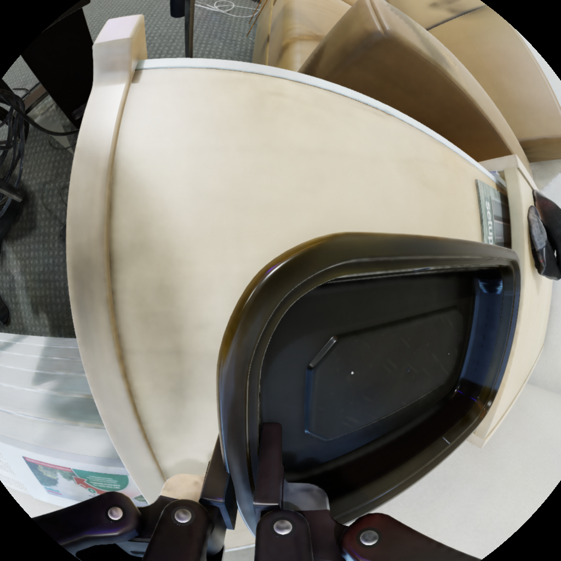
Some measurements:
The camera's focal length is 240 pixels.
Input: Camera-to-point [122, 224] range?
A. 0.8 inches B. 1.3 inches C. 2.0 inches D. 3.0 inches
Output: D
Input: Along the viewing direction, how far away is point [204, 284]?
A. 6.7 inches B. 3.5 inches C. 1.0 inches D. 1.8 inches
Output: B
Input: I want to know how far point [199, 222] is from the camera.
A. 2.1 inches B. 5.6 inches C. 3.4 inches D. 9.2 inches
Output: C
